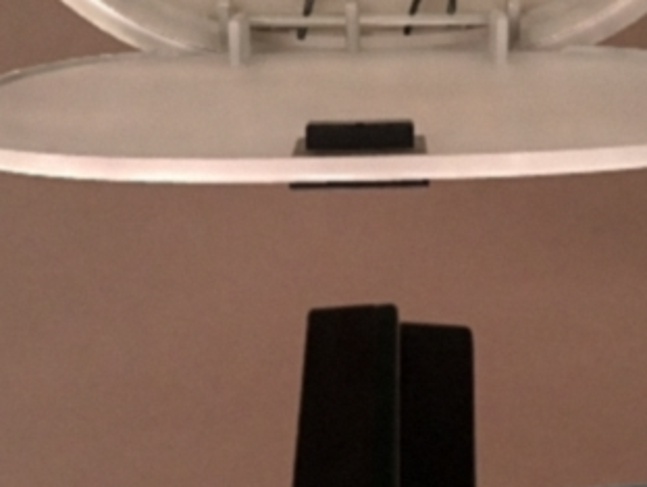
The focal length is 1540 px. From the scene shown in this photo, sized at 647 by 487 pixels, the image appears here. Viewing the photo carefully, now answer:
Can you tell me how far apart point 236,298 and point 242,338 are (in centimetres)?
1.8

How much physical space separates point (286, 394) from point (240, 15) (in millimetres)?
281

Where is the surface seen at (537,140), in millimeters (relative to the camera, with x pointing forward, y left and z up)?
(179, -25, 12)

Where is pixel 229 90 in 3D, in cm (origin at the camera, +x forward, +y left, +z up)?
(22.9, 1.4, 2.2)

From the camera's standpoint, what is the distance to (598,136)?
0.593 ft

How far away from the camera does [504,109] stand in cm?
20.5

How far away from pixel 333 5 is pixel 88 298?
24.8cm

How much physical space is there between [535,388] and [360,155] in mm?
370

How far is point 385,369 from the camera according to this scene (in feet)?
0.362

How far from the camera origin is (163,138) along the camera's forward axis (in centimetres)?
18.8

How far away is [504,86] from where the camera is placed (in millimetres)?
227

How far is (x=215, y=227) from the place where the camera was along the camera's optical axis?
0.480 metres

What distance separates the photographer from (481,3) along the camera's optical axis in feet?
0.893

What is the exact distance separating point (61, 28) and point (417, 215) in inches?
4.72

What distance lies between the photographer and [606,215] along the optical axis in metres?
0.472

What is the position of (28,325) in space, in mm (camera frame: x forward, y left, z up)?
(511, 97, -27)

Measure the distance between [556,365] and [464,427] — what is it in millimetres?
419

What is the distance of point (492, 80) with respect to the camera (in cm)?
23.5
